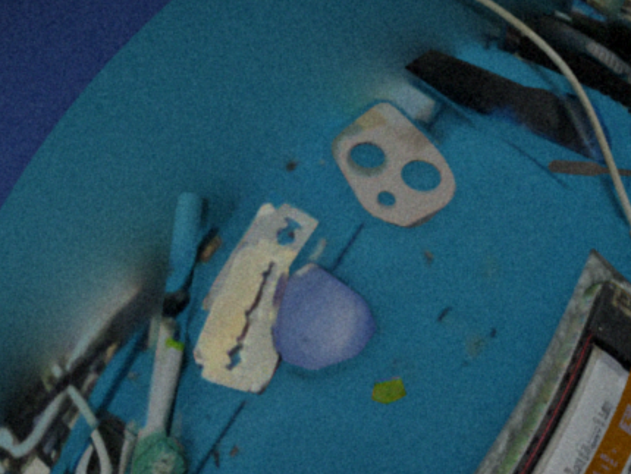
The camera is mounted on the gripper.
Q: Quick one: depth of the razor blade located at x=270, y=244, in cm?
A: Roughly 11.6 centimetres from the viewpoint.
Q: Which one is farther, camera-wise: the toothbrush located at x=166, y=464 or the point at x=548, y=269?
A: The point at x=548, y=269, I'd say.
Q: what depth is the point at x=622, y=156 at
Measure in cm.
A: Close to 12.7 centimetres.
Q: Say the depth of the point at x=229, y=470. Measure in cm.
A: 10.0 centimetres.
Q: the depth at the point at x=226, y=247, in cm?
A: About 11.8 centimetres from the camera.
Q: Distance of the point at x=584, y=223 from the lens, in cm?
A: The point at x=584, y=223 sits about 11.9 centimetres away.
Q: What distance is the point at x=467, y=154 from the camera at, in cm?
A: I'd say 12.5 centimetres.
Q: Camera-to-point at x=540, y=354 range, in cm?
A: The depth is 10.8 centimetres.
